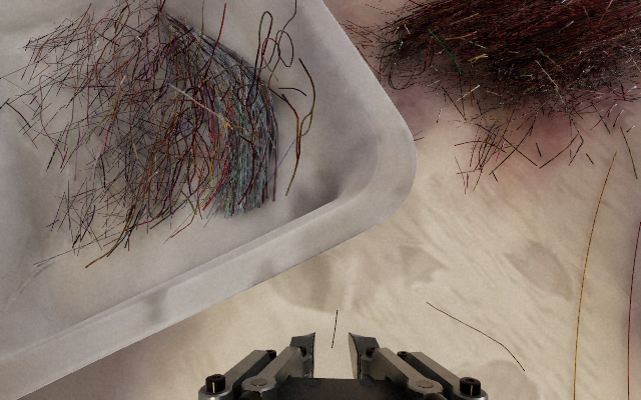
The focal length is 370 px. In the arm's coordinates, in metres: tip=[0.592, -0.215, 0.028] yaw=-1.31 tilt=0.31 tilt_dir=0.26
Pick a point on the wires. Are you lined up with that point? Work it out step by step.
Wires: at (248, 146)
Where the gripper would land: (331, 337)
Offset right in the image ≈ -0.062 m
Offset up in the image ≈ 0.135 m
Image right, in the arm's axes = (cos(yaw), sin(yaw)) = (cos(-1.31), sin(-1.31)) = (0.258, -0.966)
Image up, in the arm's axes = (-sin(yaw), cos(yaw)) = (0.966, 0.258)
Move = offset right × image right + offset up × image up = -0.062 × (0.258, -0.966) + 0.135 × (0.966, 0.258) = (0.114, 0.095) m
New position = tip + move = (0.592, -0.215) + (0.114, 0.095) = (0.706, -0.120) m
Length of the move = √(0.114² + 0.095²) = 0.148 m
Lined up (within 0.02 m)? 0.148 ≥ 0.02, so no
